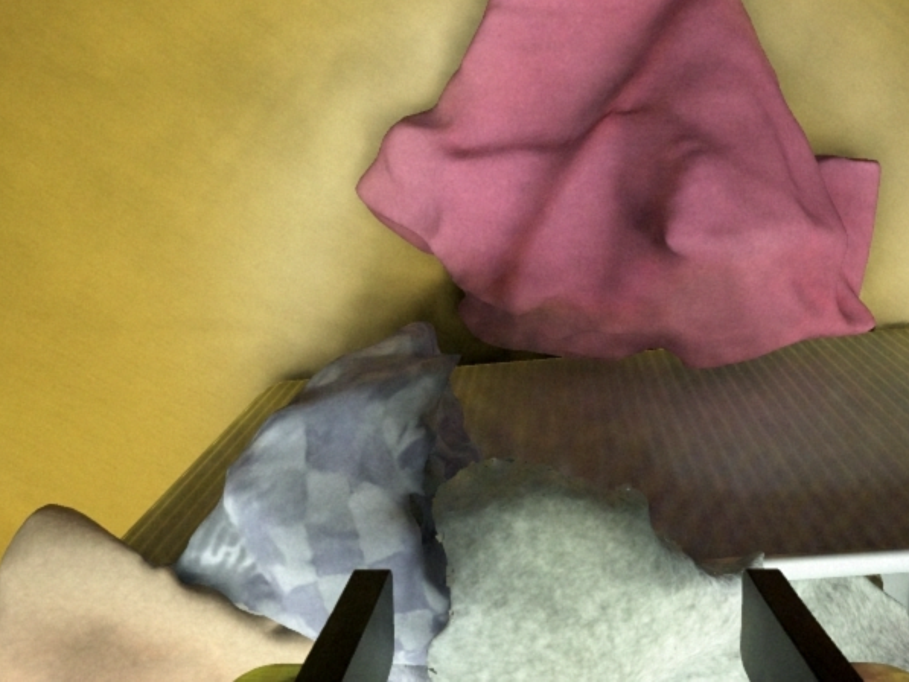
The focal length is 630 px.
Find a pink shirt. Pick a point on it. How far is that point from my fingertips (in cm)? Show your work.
Where the fingertips would meet: pixel (566, 573), depth ~ 13.7 cm
Pink shirt: pixel (661, 169), depth ~ 21.1 cm
Ahead = object depth - fingertip depth = 21.1 - 13.7 = 7.4 cm
Right of the fingertips ~ 3.5 cm
Down from the fingertips ~ -10.6 cm
Distance = sqrt(ahead**2 + right**2 + down**2) = sqrt(7.4**2 + 3.5**2 + (-10.6)**2) = 13.4 cm
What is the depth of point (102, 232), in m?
0.302
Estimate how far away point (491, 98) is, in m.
0.260
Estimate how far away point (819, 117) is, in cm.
28.1
